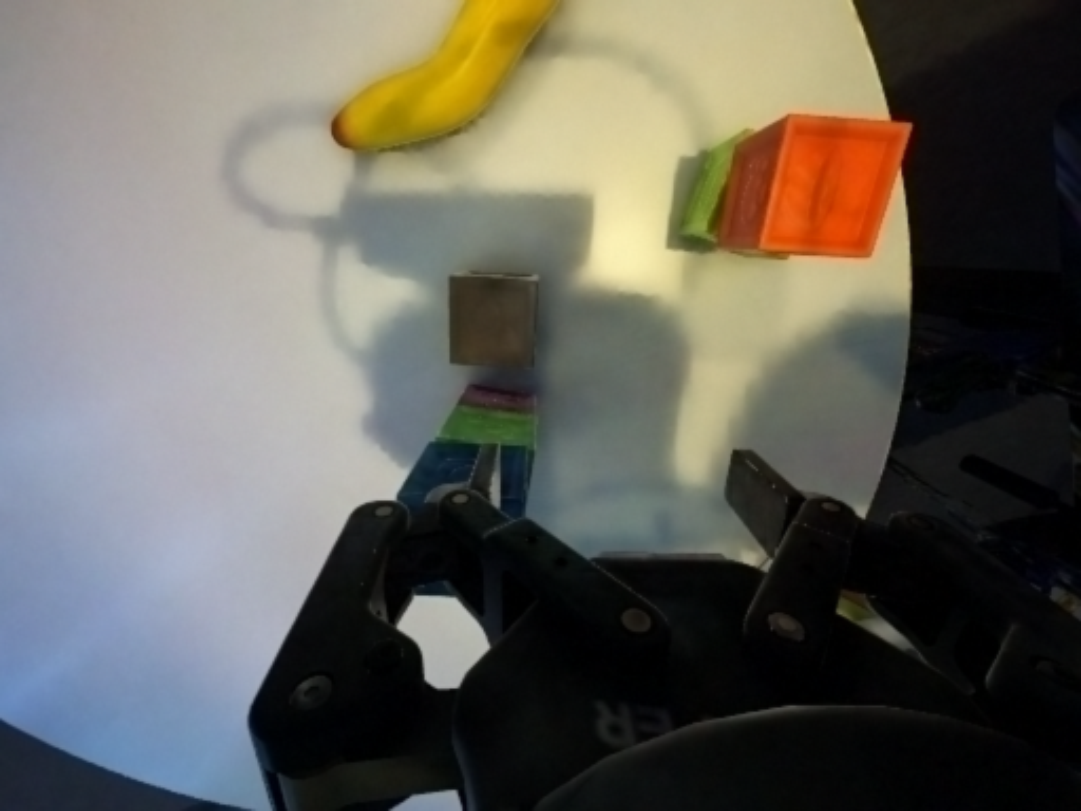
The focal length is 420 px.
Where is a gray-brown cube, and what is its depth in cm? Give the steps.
Location: (503, 336)
Endpoints: (489, 364), (494, 272)
Apparent size = sqrt((494 - 489)^2 + (364 - 272)^2) = 92 px
Real size: about 5.6 cm
Distance = focal length * real size / apparent size = 420 * 5.6 / 92 = 25.6 cm
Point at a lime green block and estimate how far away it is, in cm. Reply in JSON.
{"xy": [704, 210], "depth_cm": 25.6}
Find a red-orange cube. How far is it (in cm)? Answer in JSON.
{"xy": [786, 199], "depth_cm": 19.0}
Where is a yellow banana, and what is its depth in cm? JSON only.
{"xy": [488, 39], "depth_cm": 22.6}
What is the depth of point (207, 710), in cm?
46.2
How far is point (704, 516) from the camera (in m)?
0.37
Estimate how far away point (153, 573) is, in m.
0.40
